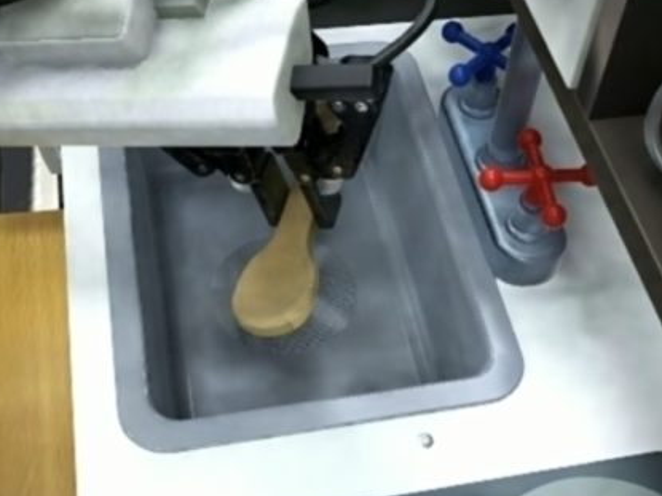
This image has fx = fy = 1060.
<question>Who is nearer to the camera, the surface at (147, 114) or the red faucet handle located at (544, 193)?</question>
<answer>surface at (147, 114)</answer>
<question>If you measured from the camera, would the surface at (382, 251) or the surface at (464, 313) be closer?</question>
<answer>surface at (464, 313)</answer>
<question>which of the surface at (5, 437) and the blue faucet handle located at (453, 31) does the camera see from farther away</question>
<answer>surface at (5, 437)</answer>
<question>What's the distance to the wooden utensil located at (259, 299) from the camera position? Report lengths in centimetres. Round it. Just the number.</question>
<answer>52</answer>
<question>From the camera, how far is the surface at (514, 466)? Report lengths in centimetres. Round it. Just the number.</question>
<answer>46</answer>
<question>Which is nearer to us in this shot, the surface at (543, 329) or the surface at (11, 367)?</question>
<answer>surface at (543, 329)</answer>
